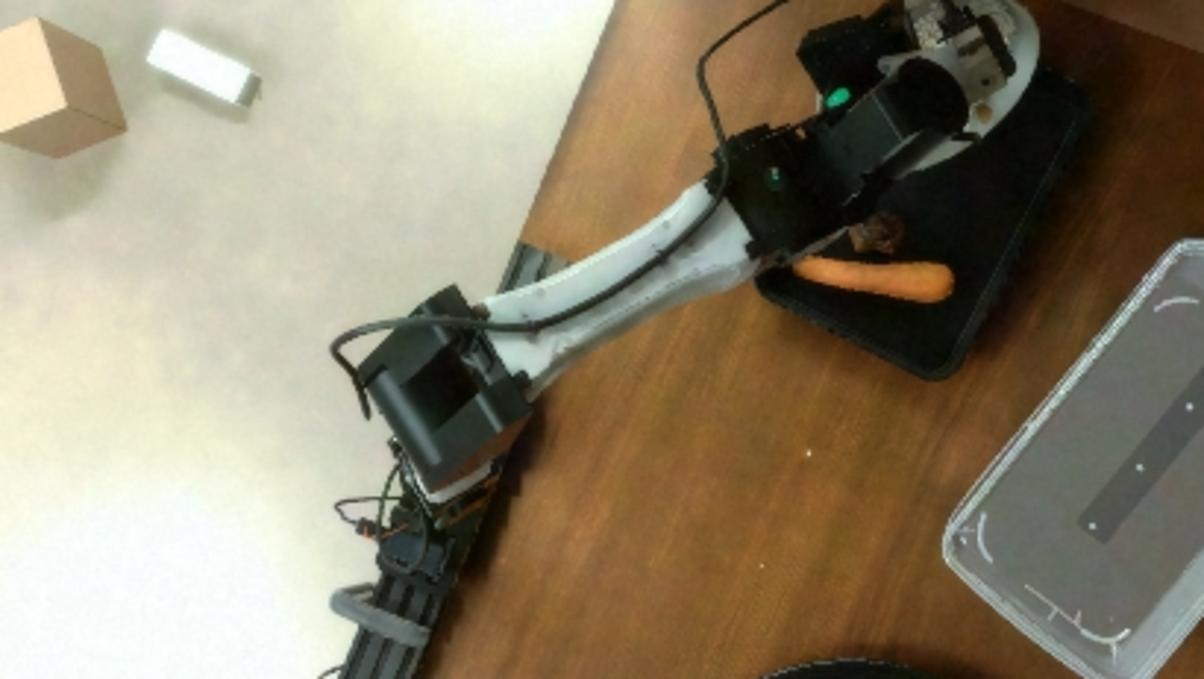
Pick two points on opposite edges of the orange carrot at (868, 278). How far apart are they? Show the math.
Actual size ≈ 12.8 cm
Endpoints: (796, 275), (953, 283)
Size in pixels = √((953 - 796)² + (283 - 275)²) = 157 px
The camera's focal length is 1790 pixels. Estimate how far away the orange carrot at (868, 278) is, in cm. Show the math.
Depth = focal length × actual size / size in pixels = 1790 × 12.8 / 157 = 145.9 cm
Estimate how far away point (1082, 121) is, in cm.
144.2
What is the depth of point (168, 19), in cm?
237.9
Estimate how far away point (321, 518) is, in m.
2.317
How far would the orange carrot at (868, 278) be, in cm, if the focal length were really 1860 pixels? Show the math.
Depth = focal length × actual size / size in pixels = 1860 × 12.8 / 157 = 151.6 cm
